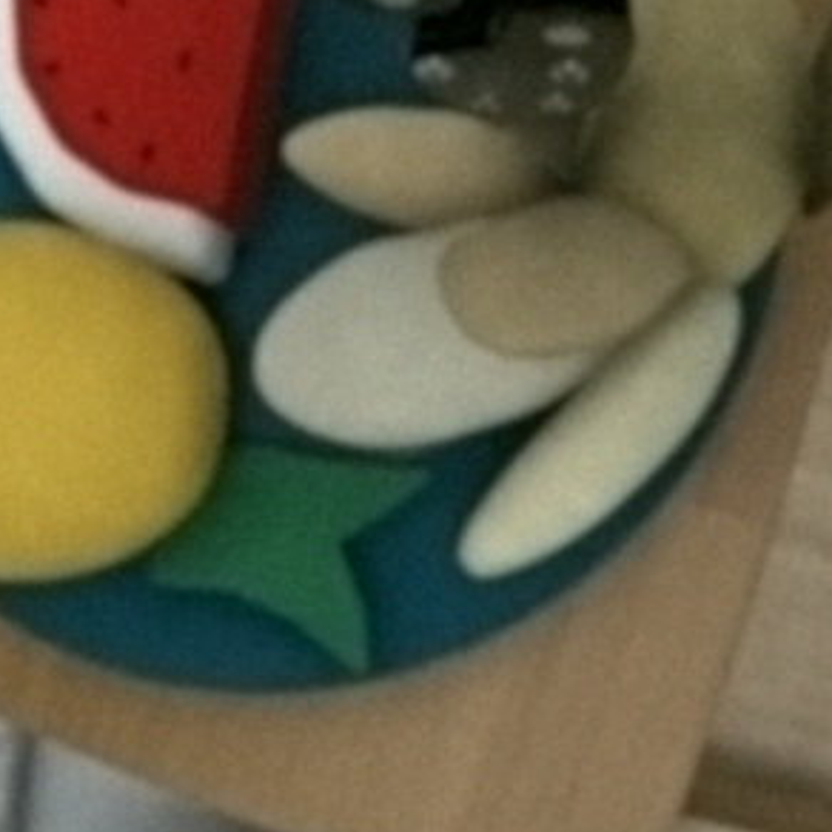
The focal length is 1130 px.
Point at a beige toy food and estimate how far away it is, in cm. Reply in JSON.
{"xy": [368, 349], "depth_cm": 18.5}
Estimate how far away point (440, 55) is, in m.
0.13
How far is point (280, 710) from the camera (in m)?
0.26
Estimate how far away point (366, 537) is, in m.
0.26
